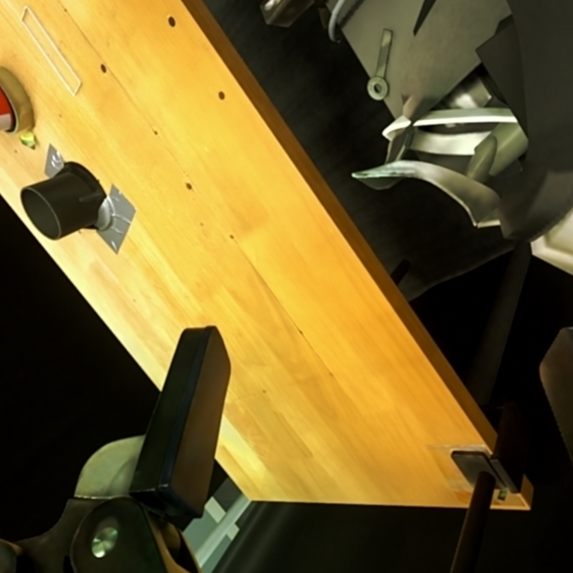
- fingertip-to-spot at pixel column 295, row 216 lateral offset (centimeters; use signs: + is left): +6.5
- left or right from the jaws to the spanner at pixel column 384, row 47: right
- the spot at pixel column 188, row 160 fingertip range (centimeters): 42.7
- the spot at pixel column 430, row 340 left/right of gripper: right
- fingertips to the spot at pixel column 430, row 340 along approach axis (centimeters): 18.0
- end effector to the spanner axial (centimeters): 27.9
